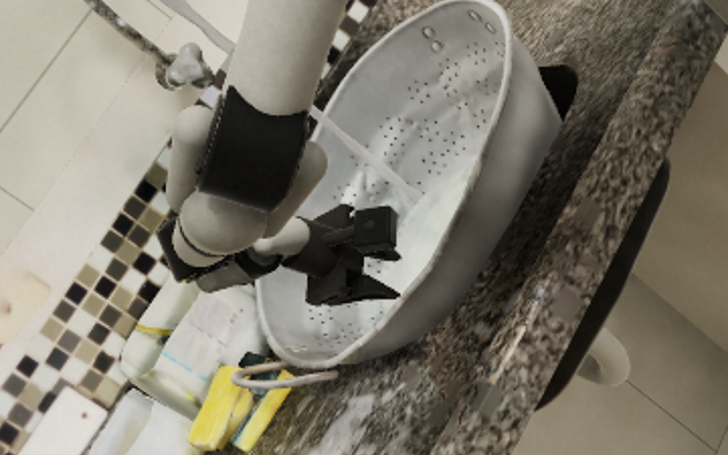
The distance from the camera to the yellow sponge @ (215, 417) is 1.274 m.
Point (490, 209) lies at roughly 1.117 m from the camera.
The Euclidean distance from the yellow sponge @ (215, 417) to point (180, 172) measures 0.544 m.
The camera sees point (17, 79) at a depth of 1.390 m.
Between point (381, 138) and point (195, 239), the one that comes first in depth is point (195, 239).
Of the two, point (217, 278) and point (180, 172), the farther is point (217, 278).
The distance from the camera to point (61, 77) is 1.417 m.
